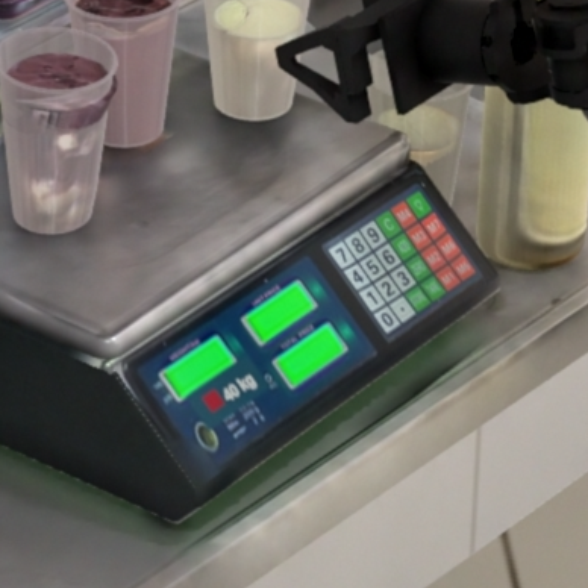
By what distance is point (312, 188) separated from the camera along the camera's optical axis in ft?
8.31

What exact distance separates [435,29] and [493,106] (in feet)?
0.60

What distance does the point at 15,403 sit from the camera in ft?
8.00

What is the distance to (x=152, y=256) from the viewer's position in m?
2.46

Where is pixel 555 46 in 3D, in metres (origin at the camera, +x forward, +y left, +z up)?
(2.381, -0.160, 0.152)

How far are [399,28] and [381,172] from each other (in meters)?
0.15

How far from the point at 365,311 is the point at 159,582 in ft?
0.87

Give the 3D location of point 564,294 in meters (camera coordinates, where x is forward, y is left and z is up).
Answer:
(2.651, -0.185, -0.001)

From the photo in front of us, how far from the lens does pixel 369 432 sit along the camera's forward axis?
2.49 m

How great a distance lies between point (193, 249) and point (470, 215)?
1.080ft

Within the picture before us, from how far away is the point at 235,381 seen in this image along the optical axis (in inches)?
95.53

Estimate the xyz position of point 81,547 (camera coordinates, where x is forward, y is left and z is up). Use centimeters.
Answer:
(239.2, 13.1, -15.6)

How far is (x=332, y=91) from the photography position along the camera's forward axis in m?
2.48

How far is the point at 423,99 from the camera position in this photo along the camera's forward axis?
247.2 cm

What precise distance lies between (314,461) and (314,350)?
70 millimetres

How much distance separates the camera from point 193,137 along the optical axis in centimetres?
258.8

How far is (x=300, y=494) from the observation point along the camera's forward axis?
7.976ft

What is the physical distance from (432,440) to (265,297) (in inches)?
6.05
